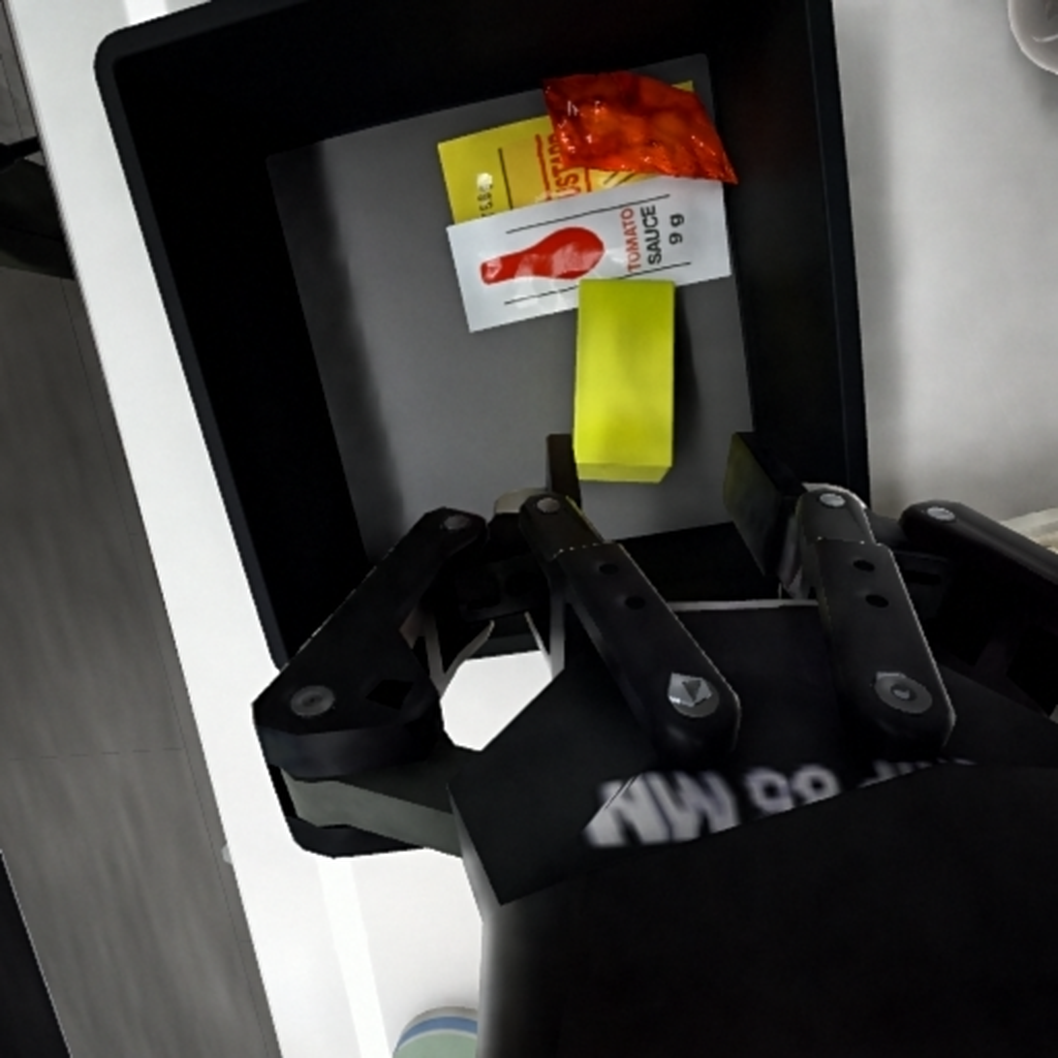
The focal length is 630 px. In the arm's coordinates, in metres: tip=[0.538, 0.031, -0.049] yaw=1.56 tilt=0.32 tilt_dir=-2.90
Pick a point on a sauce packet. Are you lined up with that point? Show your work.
Sauce packet: pixel (542, 259)
Going straight down, the gripper lands at: (640, 456)
Offset right in the image ≈ -0.031 m
Offset up in the image ≈ 0.059 m
Image right, in the arm's axes = (cos(yaw), sin(yaw)) = (cos(1.56), sin(1.56)) = (0.011, 1.000)
Image up, in the arm's axes = (-sin(yaw), cos(yaw)) = (-1.000, 0.011)
Move = offset right × image right + offset up × image up = -0.031 × (0.011, 1.000) + 0.059 × (-1.000, 0.011) = (-0.059, -0.030) m
Target = tip + move = (0.538, 0.031) + (-0.059, -0.030) = (0.479, 0.001) m
Distance to move = √((-0.059)² + (-0.030)²) = 0.066 m
Lined up (within 0.02 m)? 0.066 ≥ 0.02, so no
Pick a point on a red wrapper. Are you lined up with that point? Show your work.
Red wrapper: pixel (623, 139)
Going straight down, the gripper lands at: (640, 456)
Offset right in the image ≈ -0.006 m
Offset up in the image ≈ 0.091 m
Image right, in the arm's axes = (cos(yaw), sin(yaw)) = (cos(1.56), sin(1.56)) = (0.011, 1.000)
Image up, in the arm's axes = (-sin(yaw), cos(yaw)) = (-1.000, 0.011)
Move = offset right × image right + offset up × image up = -0.006 × (0.011, 1.000) + 0.091 × (-1.000, 0.011) = (-0.091, -0.005) m
Target = tip + move = (0.538, 0.031) + (-0.091, -0.005) = (0.447, 0.026) m
Distance to move = √((-0.091)² + (-0.005)²) = 0.091 m
Lined up (within 0.02 m)? 0.091 ≥ 0.02, so no
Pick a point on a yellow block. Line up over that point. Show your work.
Yellow block: pixel (604, 414)
Going straight down, the gripper lands at: (640, 456)
Offset right in the image ≈ -0.011 m
Offset up in the image ≈ 0.012 m
Image right, in the arm's axes = (cos(yaw), sin(yaw)) = (cos(1.56), sin(1.56)) = (0.011, 1.000)
Image up, in the arm's axes = (-sin(yaw), cos(yaw)) = (-1.000, 0.011)
Move = offset right × image right + offset up × image up = -0.011 × (0.011, 1.000) + 0.012 × (-1.000, 0.011) = (-0.012, -0.011) m
Target = tip + move = (0.538, 0.031) + (-0.012, -0.011) = (0.526, 0.020) m
Distance to move = √((-0.012)² + (-0.011)²) = 0.016 m
Lined up to begin with (within 0.02 m)? 0.016 < 0.02, so yes
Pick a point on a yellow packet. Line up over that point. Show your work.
Yellow packet: pixel (507, 162)
Going straight down, the gripper lands at: (640, 456)
Offset right in the image ≈ -0.041 m
Offset up in the image ≈ 0.087 m
Image right, in the arm's axes = (cos(yaw), sin(yaw)) = (cos(1.56), sin(1.56)) = (0.011, 1.000)
Image up, in the arm's axes = (-sin(yaw), cos(yaw)) = (-1.000, 0.011)
Move = offset right × image right + offset up × image up = -0.041 × (0.011, 1.000) + 0.087 × (-1.000, 0.011) = (-0.087, -0.040) m
Target = tip + move = (0.538, 0.031) + (-0.087, -0.040) = (0.451, -0.009) m
Distance to move = √((-0.087)² + (-0.040)²) = 0.096 m
Lined up to begin with (within 0.02 m)? 0.096 ≥ 0.02, so no
